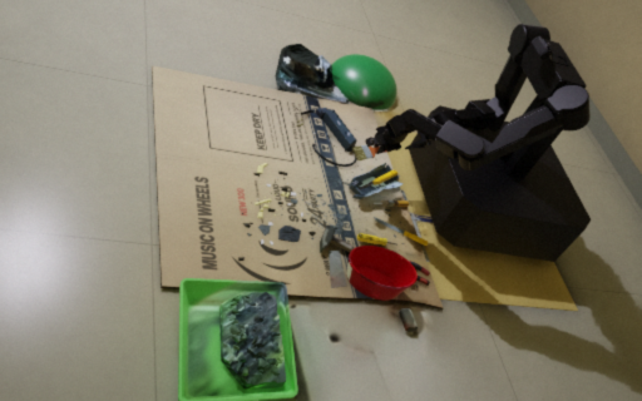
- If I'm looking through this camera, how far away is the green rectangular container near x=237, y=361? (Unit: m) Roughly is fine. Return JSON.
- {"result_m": 2.0}
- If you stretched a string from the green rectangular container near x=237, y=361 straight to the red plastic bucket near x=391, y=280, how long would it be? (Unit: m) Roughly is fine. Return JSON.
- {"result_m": 0.7}
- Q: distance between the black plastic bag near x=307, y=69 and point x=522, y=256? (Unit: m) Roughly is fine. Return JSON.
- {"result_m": 1.3}
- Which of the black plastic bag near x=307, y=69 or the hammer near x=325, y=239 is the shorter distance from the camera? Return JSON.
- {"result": "hammer"}
